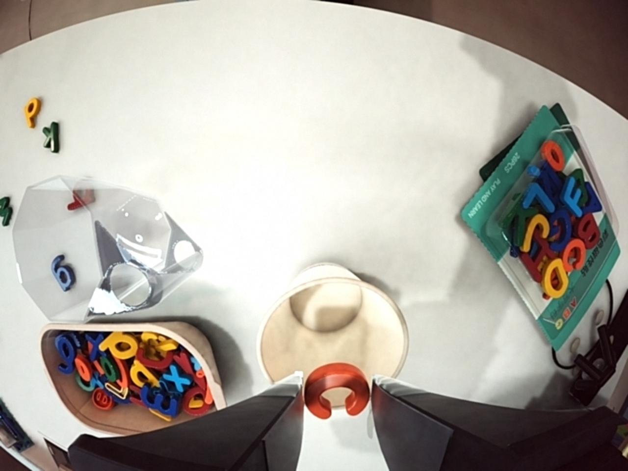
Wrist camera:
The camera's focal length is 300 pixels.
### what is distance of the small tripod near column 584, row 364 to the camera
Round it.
21 cm

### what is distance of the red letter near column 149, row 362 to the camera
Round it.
19 cm

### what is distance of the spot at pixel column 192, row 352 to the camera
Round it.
17 cm

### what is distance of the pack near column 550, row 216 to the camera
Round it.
17 cm

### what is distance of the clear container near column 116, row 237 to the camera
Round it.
13 cm

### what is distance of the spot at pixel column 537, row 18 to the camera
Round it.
86 cm

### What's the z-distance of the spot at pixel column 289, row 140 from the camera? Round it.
21 cm

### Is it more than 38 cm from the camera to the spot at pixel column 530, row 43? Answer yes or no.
Yes

